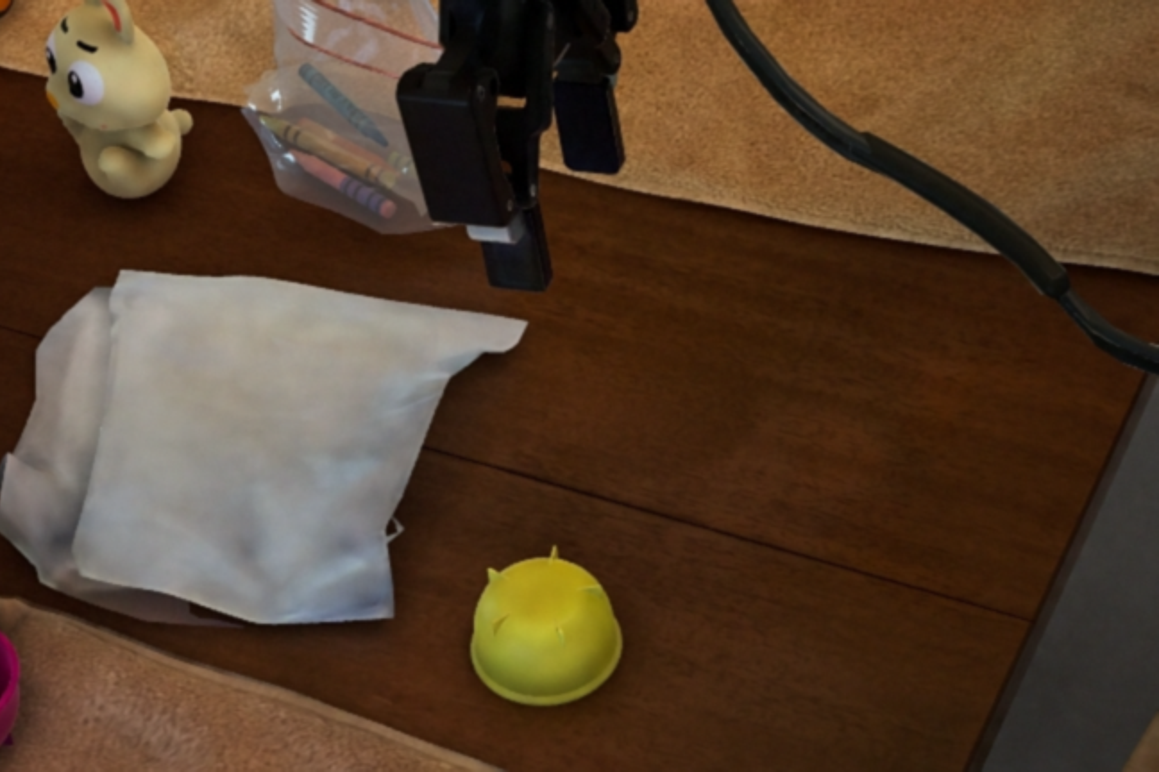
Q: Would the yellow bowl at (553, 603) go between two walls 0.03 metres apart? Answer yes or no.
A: no
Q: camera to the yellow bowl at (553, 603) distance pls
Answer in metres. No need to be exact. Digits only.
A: 1.3
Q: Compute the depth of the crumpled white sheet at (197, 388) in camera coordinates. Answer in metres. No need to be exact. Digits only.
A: 1.4
